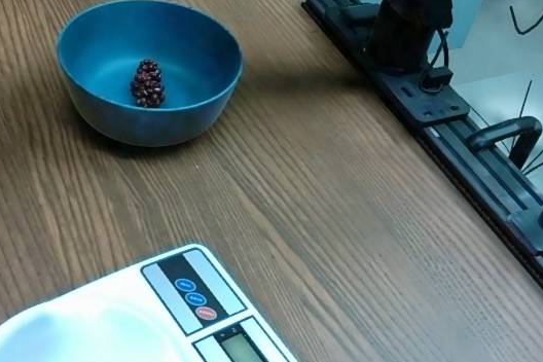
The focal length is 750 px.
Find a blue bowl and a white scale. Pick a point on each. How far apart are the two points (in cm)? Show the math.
Blue bowl: pixel (118, 28), depth ~ 74.2 cm
White scale: pixel (89, 359), depth ~ 48.1 cm
Gap across the image ~ 25.7 cm
Depth gap = 74.2 - 48.1 = 26.1 cm
Straight-line distance = sqrt(gap across the image**2 + depth gap**2) = sqrt(25.7**2 + 26.1**2) = 36.6 cm
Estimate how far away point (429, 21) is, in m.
0.71
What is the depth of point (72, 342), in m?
0.49
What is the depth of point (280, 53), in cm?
82.5
